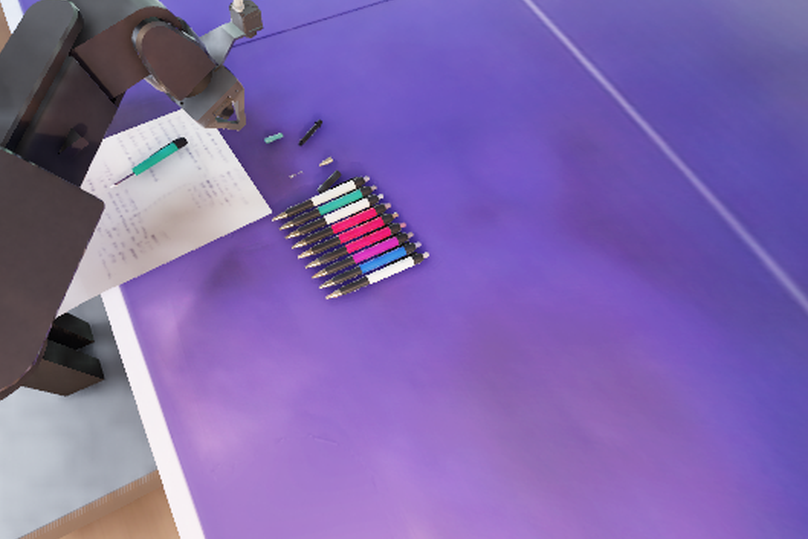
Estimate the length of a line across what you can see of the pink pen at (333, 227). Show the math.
Real size ≈ 13.7 cm
Endpoints: (292, 246), (389, 204)
Size in the image = √((389 - 292)² + (246 - 204)²) = 106 px
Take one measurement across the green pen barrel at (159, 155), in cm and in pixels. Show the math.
Real size ≈ 7.9 cm
Endpoints: (133, 172), (185, 139)
Size in the image = √((185 - 133)² + (172 - 139)²) = 62 px
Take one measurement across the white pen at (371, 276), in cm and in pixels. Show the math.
Real size ≈ 13.4 cm
Endpoints: (328, 295), (427, 252)
Size in the image = √((427 - 328)² + (295 - 252)²) = 108 px
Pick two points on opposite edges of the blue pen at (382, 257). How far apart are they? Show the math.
Real size ≈ 13.8 cm
Endpoints: (319, 286), (419, 242)
Size in the image = √((419 - 319)² + (286 - 242)²) = 109 px
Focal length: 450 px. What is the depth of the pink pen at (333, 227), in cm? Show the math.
Depth = focal length × real size / size in the image = 450 × 13.7 / 106 = 58.2 cm
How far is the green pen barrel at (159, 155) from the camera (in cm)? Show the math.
Depth = focal length × real size / size in the image = 450 × 7.9 / 62 = 57.3 cm
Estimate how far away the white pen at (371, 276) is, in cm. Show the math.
Depth = focal length × real size / size in the image = 450 × 13.4 / 108 = 55.8 cm
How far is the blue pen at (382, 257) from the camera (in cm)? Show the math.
Depth = focal length × real size / size in the image = 450 × 13.8 / 109 = 57.0 cm
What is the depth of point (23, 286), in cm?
31.7
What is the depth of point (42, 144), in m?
0.350
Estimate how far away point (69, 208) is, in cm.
34.2
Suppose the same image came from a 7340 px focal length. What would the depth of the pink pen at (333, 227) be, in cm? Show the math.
Depth = focal length × real size / size in the image = 7340 × 13.7 / 106 = 948.7 cm
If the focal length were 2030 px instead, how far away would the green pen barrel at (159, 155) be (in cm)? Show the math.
Depth = focal length × real size / size in the image = 2030 × 7.9 / 62 = 258.7 cm
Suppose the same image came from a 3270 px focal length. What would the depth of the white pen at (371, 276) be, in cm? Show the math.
Depth = focal length × real size / size in the image = 3270 × 13.4 / 108 = 405.7 cm
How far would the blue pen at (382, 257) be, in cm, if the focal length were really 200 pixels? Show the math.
Depth = focal length × real size / size in the image = 200 × 13.8 / 109 = 25.3 cm
